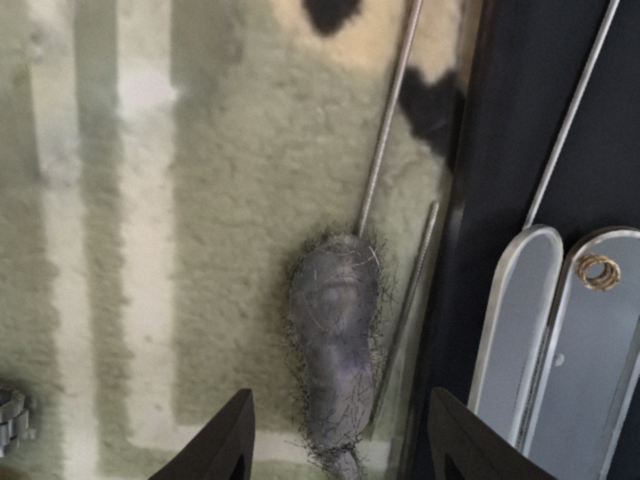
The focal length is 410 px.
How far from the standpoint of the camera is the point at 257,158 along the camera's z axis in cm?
12.9

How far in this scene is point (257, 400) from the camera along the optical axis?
157mm

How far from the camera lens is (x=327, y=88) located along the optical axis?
0.404 ft

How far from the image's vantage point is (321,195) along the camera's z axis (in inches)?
5.22

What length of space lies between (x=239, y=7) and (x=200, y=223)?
6.5cm

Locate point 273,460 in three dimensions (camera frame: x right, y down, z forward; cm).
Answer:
(-1.9, 8.8, 16.6)

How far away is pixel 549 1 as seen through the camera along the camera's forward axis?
0.352 feet

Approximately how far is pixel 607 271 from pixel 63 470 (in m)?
0.213

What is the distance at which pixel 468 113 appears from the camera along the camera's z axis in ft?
0.389

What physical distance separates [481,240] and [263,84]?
8.1 cm

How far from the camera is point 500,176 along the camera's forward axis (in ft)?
0.400

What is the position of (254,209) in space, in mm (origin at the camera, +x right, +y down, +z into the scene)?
(-21, -10, 134)

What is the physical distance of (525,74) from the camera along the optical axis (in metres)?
0.113

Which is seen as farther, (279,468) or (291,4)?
(279,468)

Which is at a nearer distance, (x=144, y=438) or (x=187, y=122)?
(x=187, y=122)

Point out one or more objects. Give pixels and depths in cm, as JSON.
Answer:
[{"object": "gold ring", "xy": [610, 265], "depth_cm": 12.1}, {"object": "thin metal rod", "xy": [574, 100], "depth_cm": 11.3}, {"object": "long steel needle", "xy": [413, 24], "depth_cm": 11.5}]

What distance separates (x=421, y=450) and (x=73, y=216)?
0.147 m

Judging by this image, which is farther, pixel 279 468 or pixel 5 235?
pixel 279 468
